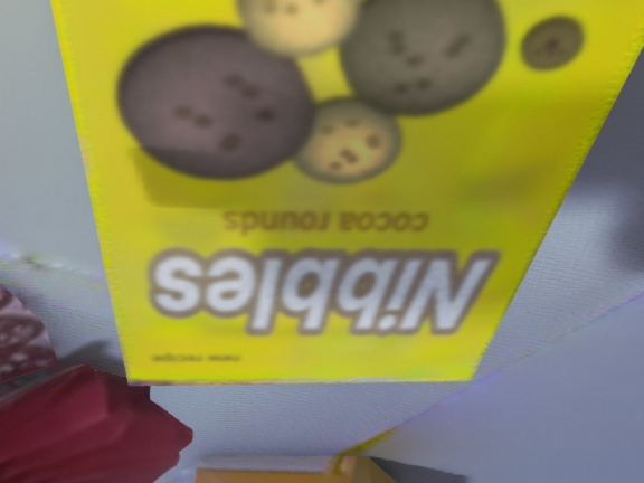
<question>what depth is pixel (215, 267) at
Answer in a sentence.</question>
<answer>The distance between the lens and pixel (215, 267) is 5.3 in.</answer>
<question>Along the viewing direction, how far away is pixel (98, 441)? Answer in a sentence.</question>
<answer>The distance between the lens and pixel (98, 441) is 9.6 in.</answer>
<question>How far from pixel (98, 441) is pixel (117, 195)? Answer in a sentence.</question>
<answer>Measured point to point, pixel (117, 195) and pixel (98, 441) are 6.2 in apart.</answer>
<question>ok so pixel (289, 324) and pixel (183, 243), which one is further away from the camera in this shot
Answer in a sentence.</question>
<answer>Comparing pixel (289, 324) with pixel (183, 243), the object at greater depth is pixel (289, 324).</answer>
